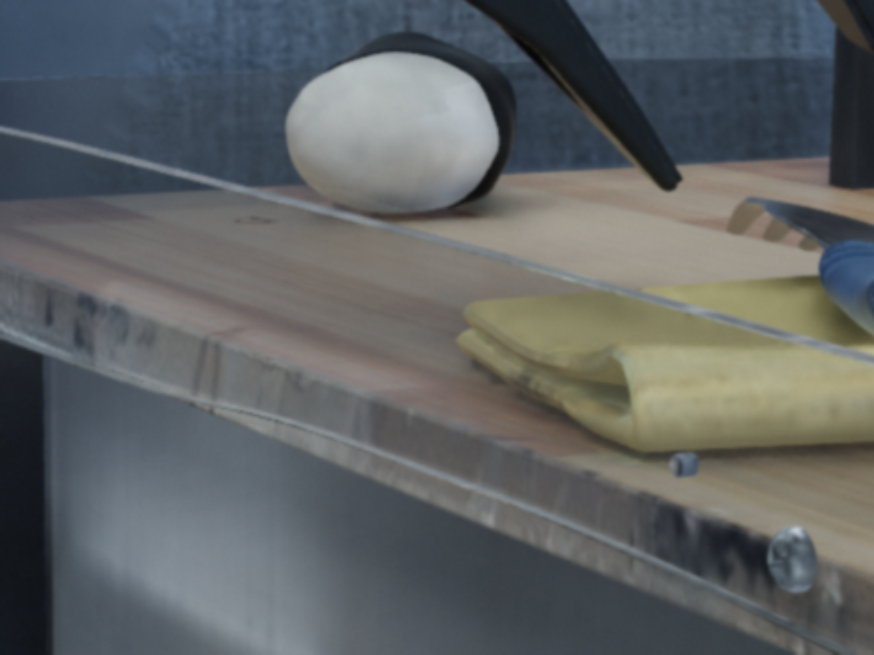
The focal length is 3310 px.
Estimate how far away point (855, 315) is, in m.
0.461
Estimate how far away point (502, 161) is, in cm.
68.0
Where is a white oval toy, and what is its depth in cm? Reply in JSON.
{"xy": [428, 114], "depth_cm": 66.2}
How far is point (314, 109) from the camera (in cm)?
66.0
